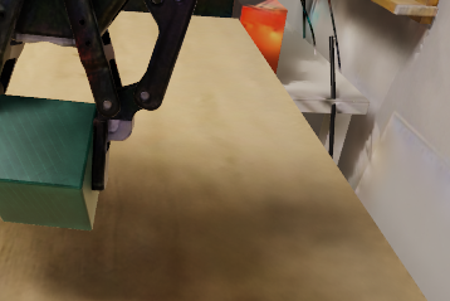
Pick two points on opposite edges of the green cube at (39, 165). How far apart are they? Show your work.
Actual size ≈ 6.8 cm
Opposite edges: (34, 225), (46, 98)
Size in pixels = √((46 - 34)² + (225 - 98)²) = 128 px
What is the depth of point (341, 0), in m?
1.29
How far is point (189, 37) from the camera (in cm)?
79.2
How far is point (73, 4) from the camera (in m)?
0.25
